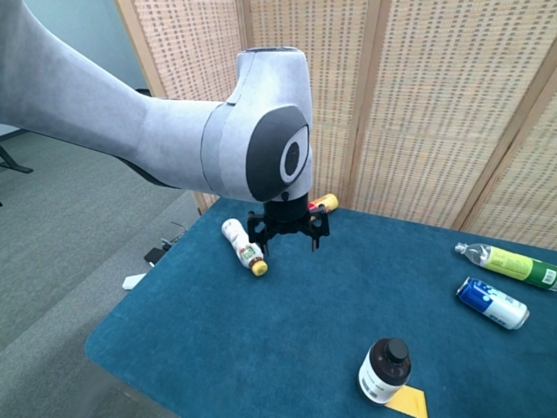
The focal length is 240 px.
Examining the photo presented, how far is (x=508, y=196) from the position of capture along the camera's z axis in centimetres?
90.6

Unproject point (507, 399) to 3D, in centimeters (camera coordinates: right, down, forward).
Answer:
(43.1, 35.7, 44.4)

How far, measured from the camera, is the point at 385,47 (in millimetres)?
779

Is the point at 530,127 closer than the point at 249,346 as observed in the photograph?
No

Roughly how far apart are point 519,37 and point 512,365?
0.829m

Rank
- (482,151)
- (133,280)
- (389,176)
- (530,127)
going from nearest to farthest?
1. (530,127)
2. (482,151)
3. (389,176)
4. (133,280)

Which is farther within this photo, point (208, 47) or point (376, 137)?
point (376, 137)

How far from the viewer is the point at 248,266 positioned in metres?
0.671

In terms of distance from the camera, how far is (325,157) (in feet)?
3.655

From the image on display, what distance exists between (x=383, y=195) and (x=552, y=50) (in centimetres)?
64.1

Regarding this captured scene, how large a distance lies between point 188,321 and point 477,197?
1.119 meters

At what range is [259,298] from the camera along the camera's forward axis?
632 millimetres

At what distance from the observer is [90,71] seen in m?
0.165

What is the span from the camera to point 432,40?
0.723 m

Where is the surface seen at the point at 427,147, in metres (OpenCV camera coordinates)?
(0.572, -0.234, 0.905)

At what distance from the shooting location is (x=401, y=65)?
2.593ft

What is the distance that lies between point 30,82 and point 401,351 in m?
0.469
